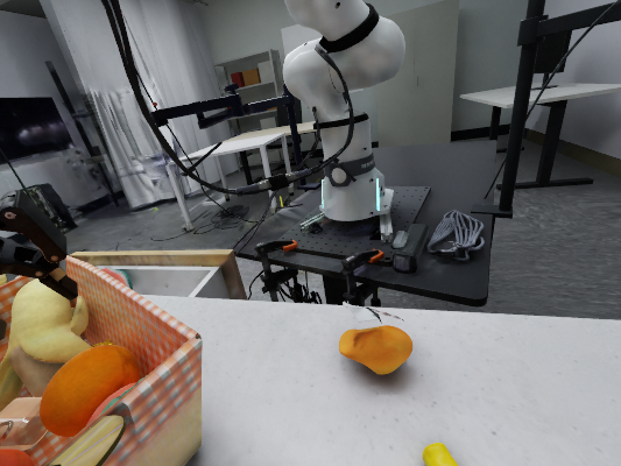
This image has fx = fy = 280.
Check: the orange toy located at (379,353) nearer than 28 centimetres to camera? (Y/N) Y
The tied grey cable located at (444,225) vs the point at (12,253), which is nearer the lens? the point at (12,253)
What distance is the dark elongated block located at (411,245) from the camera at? 59.4 centimetres
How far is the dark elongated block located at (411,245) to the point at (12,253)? 58.9 centimetres
